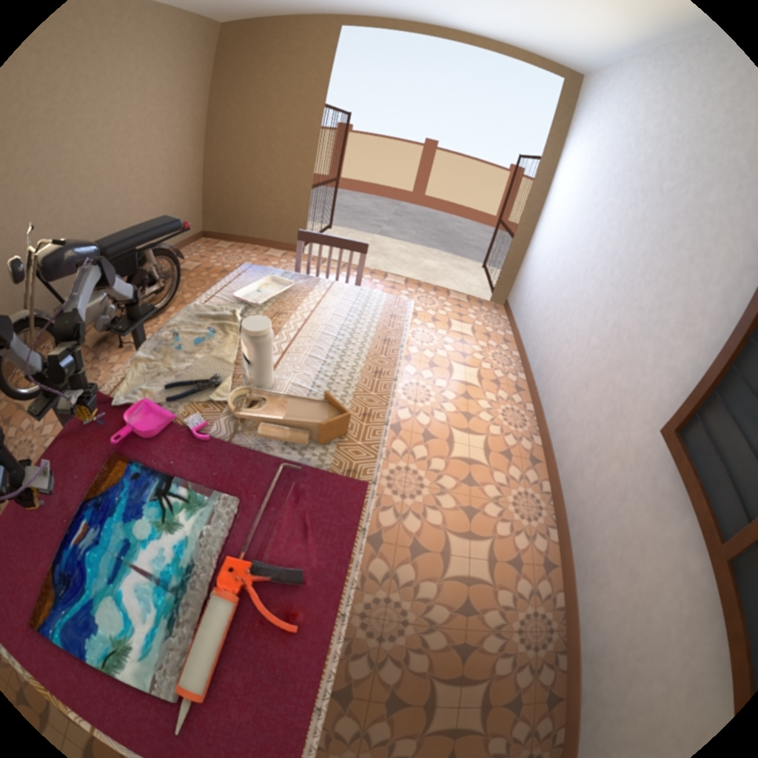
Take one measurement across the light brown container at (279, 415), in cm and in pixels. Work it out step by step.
Actual size ≈ 29.2 cm
Edges: (235, 413), (350, 419)
Size in the image = sqrt((350 - 235)^2 + (419 - 413)^2) = 115 px
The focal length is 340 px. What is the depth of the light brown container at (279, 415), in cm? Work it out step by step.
Distance from the camera = focal length * actual size / size in the image = 340 * 29.2 / 115 = 86.3 cm
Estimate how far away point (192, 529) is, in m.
0.584
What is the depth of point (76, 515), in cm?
50.2
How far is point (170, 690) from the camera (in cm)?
32.6
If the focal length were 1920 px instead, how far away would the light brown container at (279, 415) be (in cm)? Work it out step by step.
Distance from the camera = focal length * actual size / size in the image = 1920 * 29.2 / 115 = 487.5 cm
